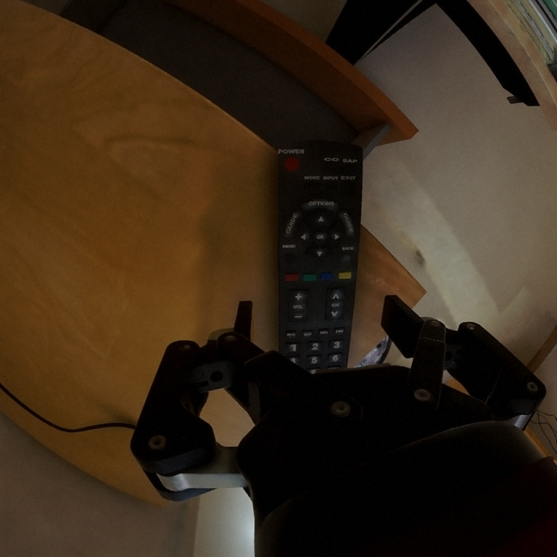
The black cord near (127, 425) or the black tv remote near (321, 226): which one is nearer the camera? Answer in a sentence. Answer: It's the black tv remote.
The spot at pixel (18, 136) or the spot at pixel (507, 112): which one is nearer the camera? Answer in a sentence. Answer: It's the spot at pixel (18, 136).
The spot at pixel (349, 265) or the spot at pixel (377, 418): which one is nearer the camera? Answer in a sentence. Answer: It's the spot at pixel (377, 418).
